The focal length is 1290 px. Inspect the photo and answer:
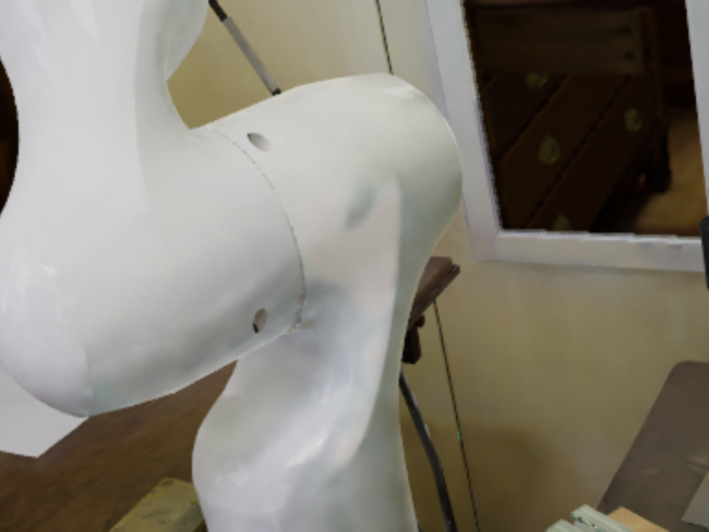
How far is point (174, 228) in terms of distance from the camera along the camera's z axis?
551 millimetres

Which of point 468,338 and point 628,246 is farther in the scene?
point 468,338

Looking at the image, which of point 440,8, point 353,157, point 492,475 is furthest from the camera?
point 492,475

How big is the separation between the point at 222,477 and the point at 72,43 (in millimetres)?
223

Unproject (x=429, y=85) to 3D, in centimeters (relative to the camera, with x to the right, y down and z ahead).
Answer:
(10.4, -25.0, 179.5)

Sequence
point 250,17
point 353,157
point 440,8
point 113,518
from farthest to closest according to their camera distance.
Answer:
point 250,17, point 440,8, point 113,518, point 353,157

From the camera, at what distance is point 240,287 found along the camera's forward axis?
56.6 centimetres

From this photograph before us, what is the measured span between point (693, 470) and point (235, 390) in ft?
3.061

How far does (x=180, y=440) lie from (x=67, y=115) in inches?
22.50

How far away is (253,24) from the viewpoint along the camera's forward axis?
74.50 inches

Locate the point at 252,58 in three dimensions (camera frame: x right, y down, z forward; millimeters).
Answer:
(-56, -114, 705)

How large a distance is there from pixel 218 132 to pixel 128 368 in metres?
0.122

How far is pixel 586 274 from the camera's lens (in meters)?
1.815

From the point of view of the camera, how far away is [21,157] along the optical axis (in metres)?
0.587

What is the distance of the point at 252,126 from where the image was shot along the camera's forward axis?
0.599 metres

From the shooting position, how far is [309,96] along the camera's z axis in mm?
621

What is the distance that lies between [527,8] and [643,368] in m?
0.545

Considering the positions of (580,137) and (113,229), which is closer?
(113,229)

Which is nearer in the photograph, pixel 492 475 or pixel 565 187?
pixel 565 187

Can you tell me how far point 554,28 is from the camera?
164.9cm

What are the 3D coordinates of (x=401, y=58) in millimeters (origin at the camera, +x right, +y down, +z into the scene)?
(65, -289, 1796)

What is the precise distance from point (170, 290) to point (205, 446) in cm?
13.8

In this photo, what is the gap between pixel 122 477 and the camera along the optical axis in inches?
41.67
